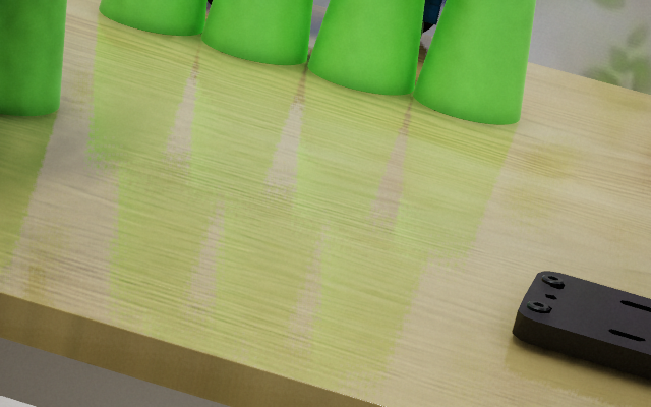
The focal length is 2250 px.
> More than 220 centimeters between the camera and the green cup seen at (491, 86)? (yes/no)
no
> More than 200 centimeters between the camera and point (650, 190)? (yes/no)
no
> More than 240 centimeters between the camera and point (406, 105)? (yes/no)
no
> More than 70 centimeters between the camera and point (97, 214)? (yes/no)
yes
> More than 180 centimeters between the camera and point (124, 75)? (yes/no)
no
> More than 70 centimeters between the camera and point (435, 157)? (yes/no)
yes
> What is the Euclidean distance between point (531, 351) and the green cup seen at (491, 86)? Tell me briefly.
Roughly 33.8 centimeters.
